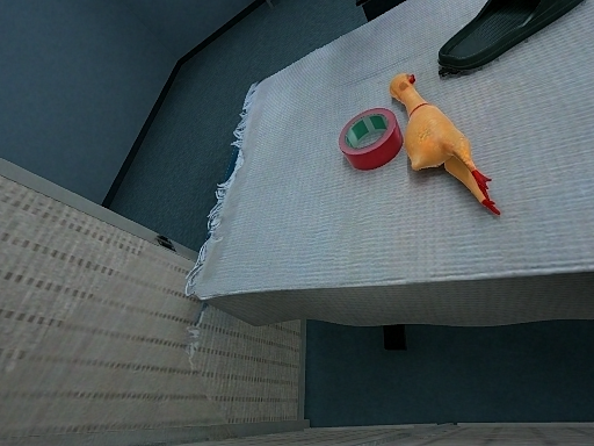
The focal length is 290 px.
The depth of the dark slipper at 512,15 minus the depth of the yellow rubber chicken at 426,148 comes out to 9 cm.
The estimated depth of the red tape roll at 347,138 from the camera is 52 cm.
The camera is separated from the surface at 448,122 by 39 cm.
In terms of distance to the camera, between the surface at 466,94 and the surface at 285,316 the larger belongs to the surface at 285,316.
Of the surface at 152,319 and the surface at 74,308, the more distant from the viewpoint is the surface at 152,319.
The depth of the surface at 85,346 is 54 cm.
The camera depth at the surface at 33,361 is 47 cm.
